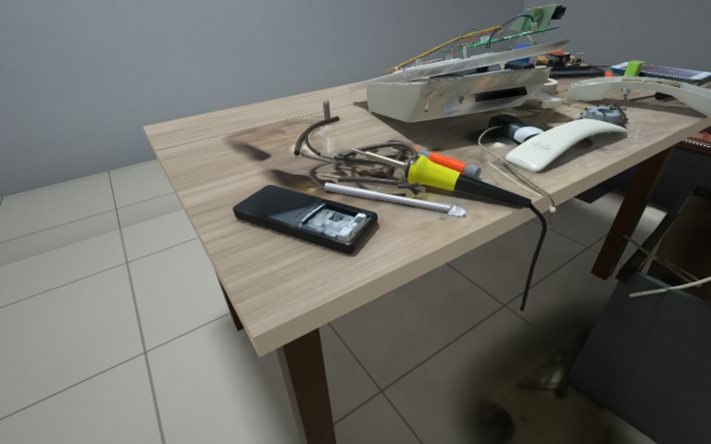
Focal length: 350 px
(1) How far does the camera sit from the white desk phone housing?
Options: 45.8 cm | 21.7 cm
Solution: 45.8 cm
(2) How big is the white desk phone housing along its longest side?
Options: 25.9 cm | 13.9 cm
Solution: 25.9 cm
